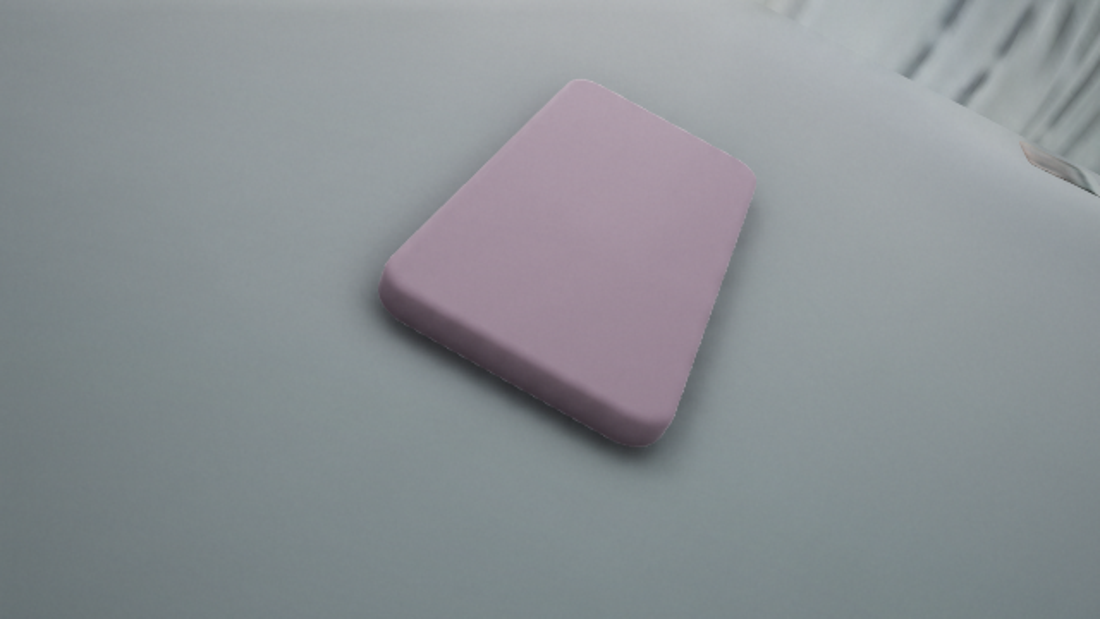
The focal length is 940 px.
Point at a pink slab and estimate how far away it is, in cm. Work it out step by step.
Location: (605, 222)
Edge pixels: (465, 183), (709, 319)
Apparent size = sqrt((709 - 465)^2 + (319 - 183)^2) = 279 px
Real size: about 6.3 cm
Depth = focal length * real size / apparent size = 940 * 6.3 / 279 = 21.2 cm
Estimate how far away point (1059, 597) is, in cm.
19.8
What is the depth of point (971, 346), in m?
0.269
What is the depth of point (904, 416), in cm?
22.8
